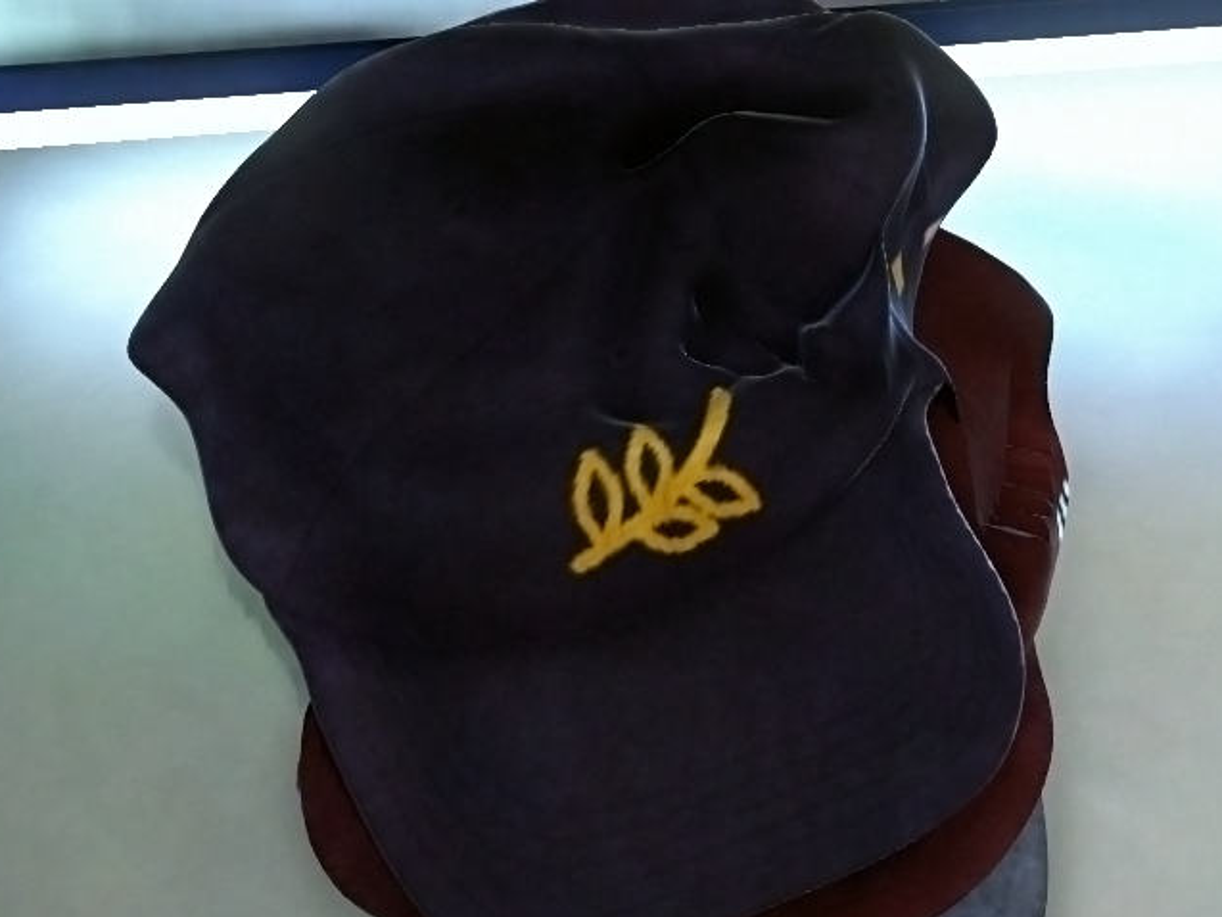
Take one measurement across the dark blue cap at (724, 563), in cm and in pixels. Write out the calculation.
Actual span ≈ 22.2 cm
Edge pixels: (457, 25), (872, 862)
Span in pixels = sqrt((872 - 457)^2 + (862 - 25)^2) = 934 px
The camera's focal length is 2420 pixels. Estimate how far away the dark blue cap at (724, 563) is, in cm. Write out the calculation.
Distance from the camera = focal length * actual span / span in pixels = 2420 * 22.2 / 934 = 57.5 cm
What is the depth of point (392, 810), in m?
0.526
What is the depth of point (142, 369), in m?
0.572
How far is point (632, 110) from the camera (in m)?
0.565
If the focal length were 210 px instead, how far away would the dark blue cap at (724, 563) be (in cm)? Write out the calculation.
Distance from the camera = focal length * actual span / span in pixels = 210 * 22.2 / 934 = 5.0 cm
